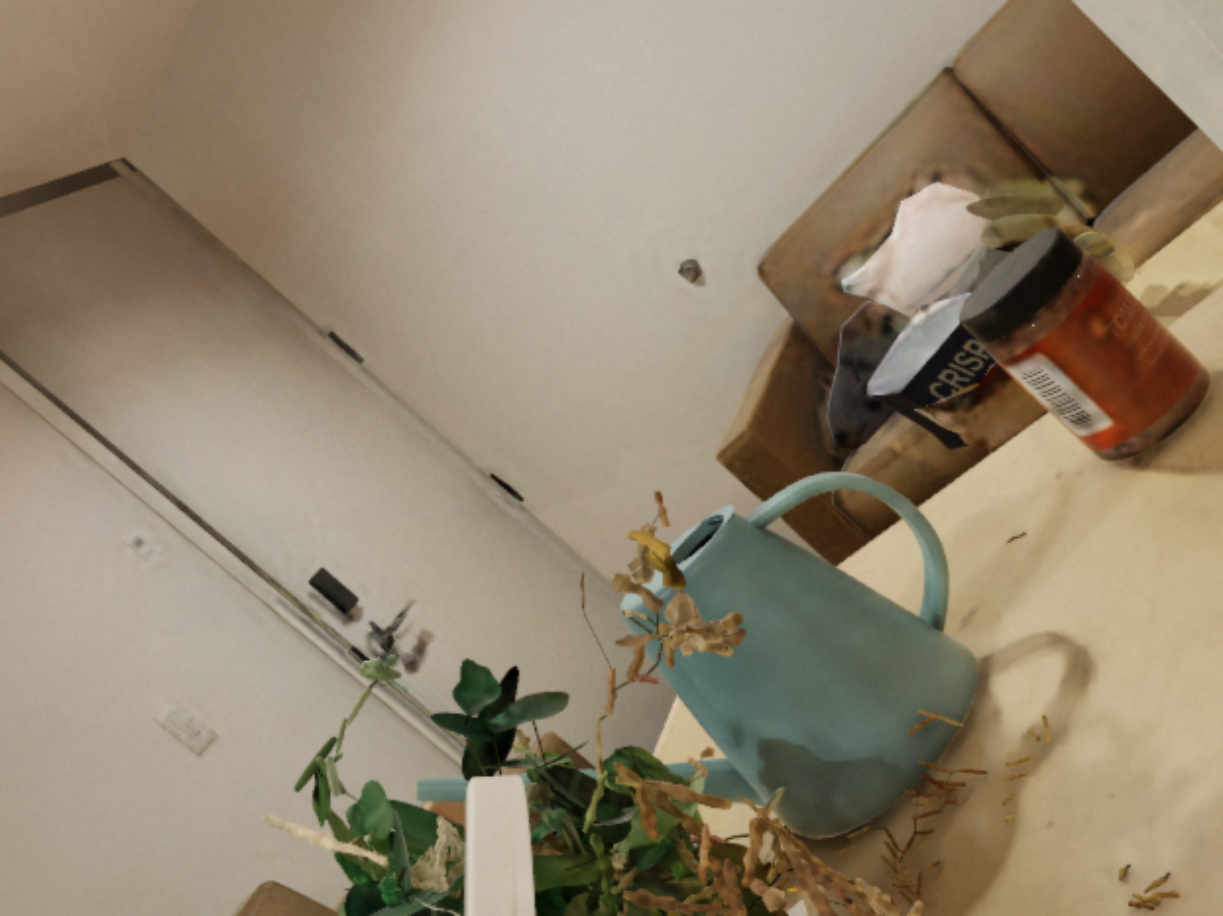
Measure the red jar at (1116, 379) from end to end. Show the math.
Real size ≈ 10.5 cm
Endpoints: (1043, 306), (1170, 434)
Apparent size = √((1170 - 1043)² + (434 - 306)²) = 180 px
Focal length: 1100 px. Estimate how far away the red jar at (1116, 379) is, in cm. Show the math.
Depth = focal length × real size / apparent size = 1100 × 10.5 / 180 = 64.2 cm
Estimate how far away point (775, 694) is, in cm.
59.7
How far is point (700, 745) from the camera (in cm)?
89.9
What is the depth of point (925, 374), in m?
1.770
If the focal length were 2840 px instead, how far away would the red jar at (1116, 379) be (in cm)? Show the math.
Depth = focal length × real size / apparent size = 2840 × 10.5 / 180 = 165.7 cm
